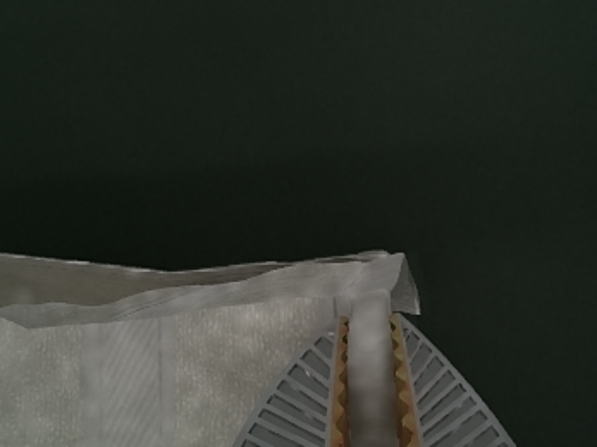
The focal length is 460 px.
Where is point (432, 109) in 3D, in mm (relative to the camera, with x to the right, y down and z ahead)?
(84, -71, 274)

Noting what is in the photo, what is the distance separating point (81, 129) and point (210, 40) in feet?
0.362

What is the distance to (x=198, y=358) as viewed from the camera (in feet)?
0.426

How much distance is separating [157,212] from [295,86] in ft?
0.405

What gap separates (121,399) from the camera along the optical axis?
0.449 feet

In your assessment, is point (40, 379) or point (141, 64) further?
point (141, 64)

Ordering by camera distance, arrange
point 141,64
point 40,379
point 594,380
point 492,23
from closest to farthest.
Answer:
1. point 40,379
2. point 594,380
3. point 492,23
4. point 141,64

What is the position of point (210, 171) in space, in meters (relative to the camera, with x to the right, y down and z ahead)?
(-0.056, -0.035, 0.312)

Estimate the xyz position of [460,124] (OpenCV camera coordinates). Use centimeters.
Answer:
(10.0, -6.1, 26.8)

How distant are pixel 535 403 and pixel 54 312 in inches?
9.36

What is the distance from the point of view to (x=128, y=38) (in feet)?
1.106

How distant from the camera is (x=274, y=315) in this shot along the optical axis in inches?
4.76

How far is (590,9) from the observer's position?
0.820 ft

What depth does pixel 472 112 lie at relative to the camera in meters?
0.267

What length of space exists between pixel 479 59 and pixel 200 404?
0.805ft

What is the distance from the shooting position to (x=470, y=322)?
0.854 ft

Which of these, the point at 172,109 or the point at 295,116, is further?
the point at 172,109

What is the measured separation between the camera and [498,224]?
25.9 cm

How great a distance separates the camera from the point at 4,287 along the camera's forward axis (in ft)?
0.970

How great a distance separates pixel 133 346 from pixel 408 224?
0.180 metres

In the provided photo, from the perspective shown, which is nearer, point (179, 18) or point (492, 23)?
point (492, 23)

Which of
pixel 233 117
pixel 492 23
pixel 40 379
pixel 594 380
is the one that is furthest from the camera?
pixel 233 117
